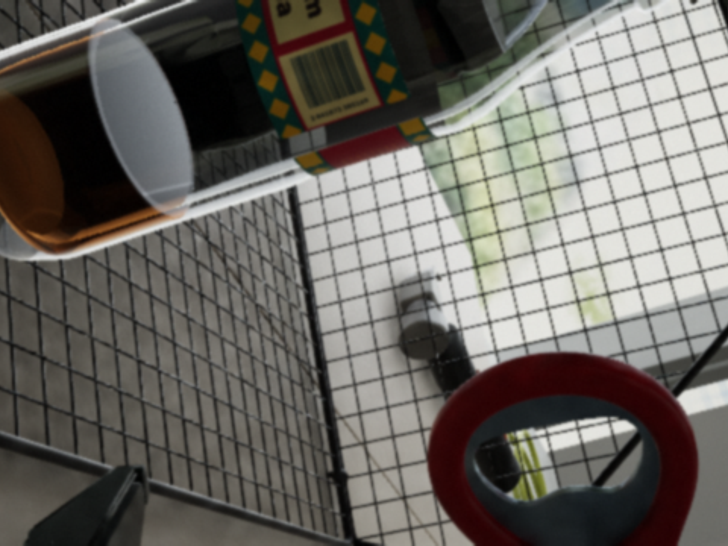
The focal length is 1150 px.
In terms of depth, which comes first from the camera: the surface at (x=548, y=460) or the red bottle opener at (x=501, y=405)? Answer: red bottle opener at (x=501, y=405)
Would the surface at (x=291, y=446) be farther from the viewpoint than the surface at (x=40, y=370)? (Y/N) Answer: Y
How far off is the surface at (x=94, y=372) from whoever took this picture (mm)? Leave out the unit. Answer: 316
Give the depth of the surface at (x=226, y=214) relative to the camera. Answer in mm. Leave out the unit. Answer: 470
Which sits further from the lens, the surface at (x=140, y=525) or the surface at (x=38, y=332)? Answer: surface at (x=38, y=332)
How much is the distance from the surface at (x=38, y=332) to the surface at (x=226, y=214) (mm)? Leave out the unit. Answer: 181
